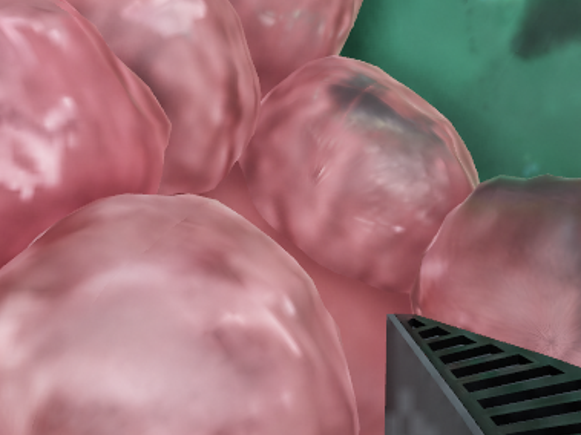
Question: Work out whether the meatball @ <233, 379> or the spot at pixel <124, 0> is the more distant one. Answer in JSON.
Answer: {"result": "spot at pixel <124, 0>"}

Question: For this image, determine the depth of the spot at pixel <158, 43>. Measure in mm. Answer in JSON.
Answer: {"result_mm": 164}

Question: Ranking the spot at pixel <135, 256> and the spot at pixel <57, 6> by distance from the camera, which comes out farther? Answer in JSON.
Answer: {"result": "spot at pixel <57, 6>"}

Question: Tell me how far into the scene the spot at pixel <101, 258> sits, measured from the camera. Measure in mm. Answer in JSON.
Answer: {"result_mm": 110}

Question: In this photo, does the spot at pixel <488, 343> lie less than 200 mm from the point the shot was taken from? Answer in JSON.
Answer: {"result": true}

Question: how far apart the meatball @ <233, 379> and the spot at pixel <488, 343>
Measure in mm. Answer in JSON.
Answer: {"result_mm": 35}

Question: Distance from the spot at pixel <135, 256> to the spot at pixel <158, 43> in mm? Answer in JSON.
Answer: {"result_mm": 67}

